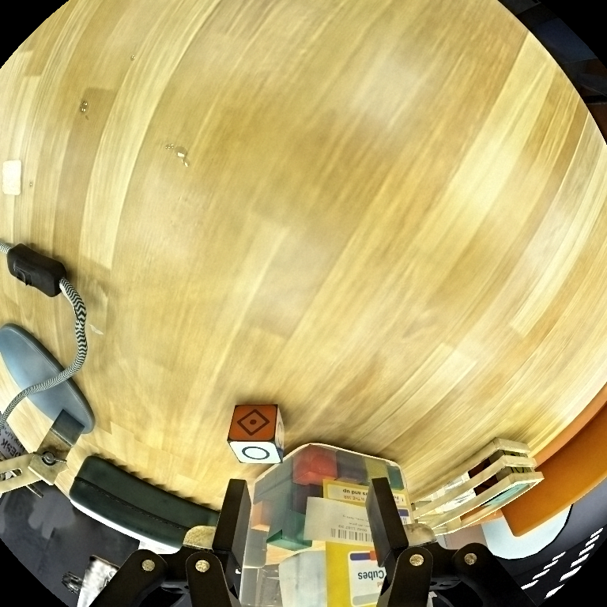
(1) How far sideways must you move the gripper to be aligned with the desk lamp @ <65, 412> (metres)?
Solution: left: 0.244
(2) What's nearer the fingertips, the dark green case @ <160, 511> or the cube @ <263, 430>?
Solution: cube
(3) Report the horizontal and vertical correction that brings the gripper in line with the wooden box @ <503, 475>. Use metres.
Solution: right: 0.198, down: 0.102
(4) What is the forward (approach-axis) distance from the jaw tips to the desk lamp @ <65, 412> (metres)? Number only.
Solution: 0.067
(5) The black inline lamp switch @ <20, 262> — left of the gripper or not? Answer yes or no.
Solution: Yes
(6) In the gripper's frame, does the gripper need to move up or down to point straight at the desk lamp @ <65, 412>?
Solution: down
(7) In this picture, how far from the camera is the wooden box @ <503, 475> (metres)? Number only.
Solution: 0.171
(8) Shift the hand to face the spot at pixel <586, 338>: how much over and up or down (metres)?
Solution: right: 0.266, up: 0.039
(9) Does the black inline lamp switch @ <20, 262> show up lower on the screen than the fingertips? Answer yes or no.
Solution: No
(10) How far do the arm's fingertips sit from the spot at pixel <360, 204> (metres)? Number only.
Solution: 0.128
